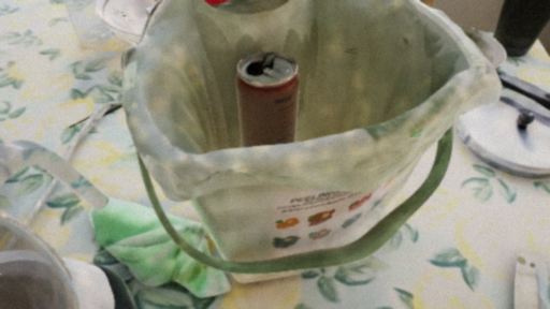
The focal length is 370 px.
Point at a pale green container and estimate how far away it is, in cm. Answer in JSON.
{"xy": [382, 108], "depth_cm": 40.4}
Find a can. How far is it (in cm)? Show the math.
Pixel: (272, 86)
Edges: (237, 100), (298, 95)
Apparent span = √((298 − 237)² + (100 − 95)²) = 61 px
Real span ≈ 5.4 cm
Depth = focal length × real span ÷ apparent span = 370 × 5.4 ÷ 61 = 32.8 cm
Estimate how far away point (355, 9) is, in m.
0.368
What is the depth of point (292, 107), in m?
0.333
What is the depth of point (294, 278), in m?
0.390
